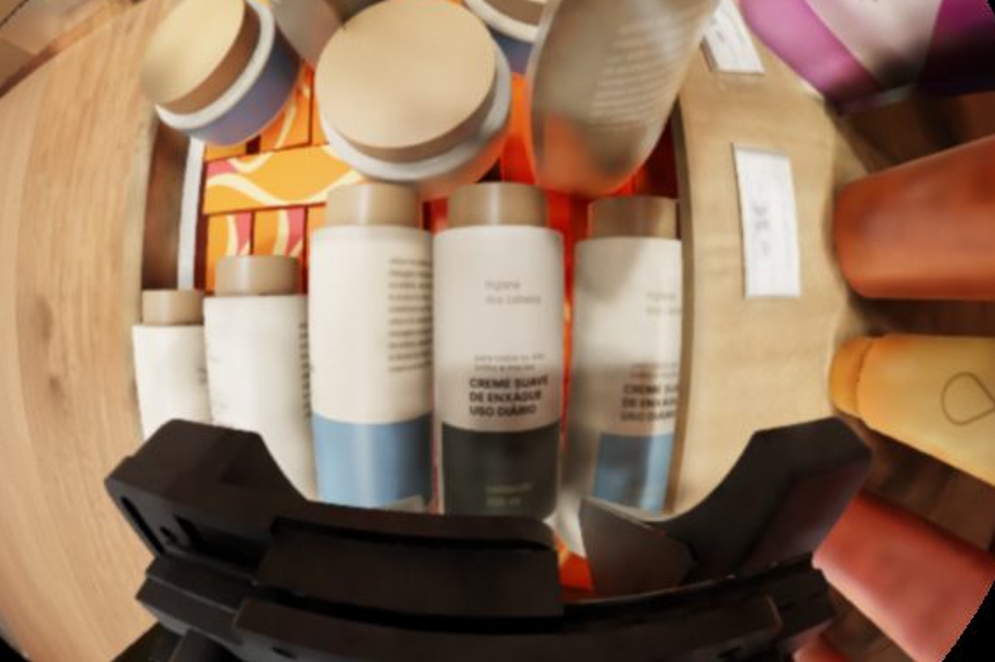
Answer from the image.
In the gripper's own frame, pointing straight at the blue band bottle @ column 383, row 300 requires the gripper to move up.
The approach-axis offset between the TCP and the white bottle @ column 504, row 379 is 0.026 m.
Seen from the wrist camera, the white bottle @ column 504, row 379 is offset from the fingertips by 0.001 m left.
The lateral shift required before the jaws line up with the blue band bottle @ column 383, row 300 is 0.049 m left.
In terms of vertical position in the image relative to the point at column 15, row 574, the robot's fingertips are further up.
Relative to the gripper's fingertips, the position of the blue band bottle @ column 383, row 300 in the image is higher.
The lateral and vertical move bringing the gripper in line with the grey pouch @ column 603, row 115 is 0.026 m right and 0.139 m up.
